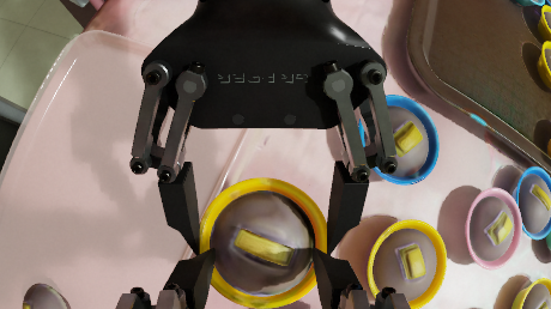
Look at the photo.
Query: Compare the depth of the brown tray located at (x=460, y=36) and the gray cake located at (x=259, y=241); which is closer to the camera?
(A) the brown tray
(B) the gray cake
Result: B
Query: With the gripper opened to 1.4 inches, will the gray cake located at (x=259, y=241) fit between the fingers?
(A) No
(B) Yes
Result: A
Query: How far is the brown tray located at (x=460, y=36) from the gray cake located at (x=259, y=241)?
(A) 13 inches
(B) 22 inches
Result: A
